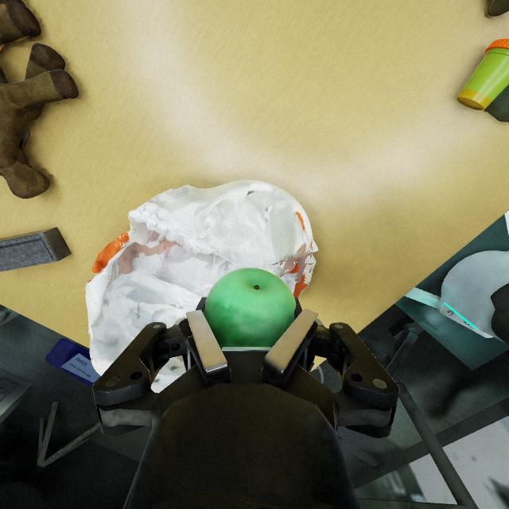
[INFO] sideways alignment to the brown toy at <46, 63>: Left: 0.242 meters
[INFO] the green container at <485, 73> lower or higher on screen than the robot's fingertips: Higher
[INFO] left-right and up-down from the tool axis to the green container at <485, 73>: Right: 0.266 meters and up: 0.225 meters
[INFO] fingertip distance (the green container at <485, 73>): 0.370 meters
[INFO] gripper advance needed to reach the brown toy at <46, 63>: 0.140 meters
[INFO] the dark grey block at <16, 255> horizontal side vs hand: Left
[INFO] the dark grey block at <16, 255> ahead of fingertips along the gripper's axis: 0.177 meters
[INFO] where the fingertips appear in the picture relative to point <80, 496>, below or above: Above
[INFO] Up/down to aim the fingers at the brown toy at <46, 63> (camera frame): Up
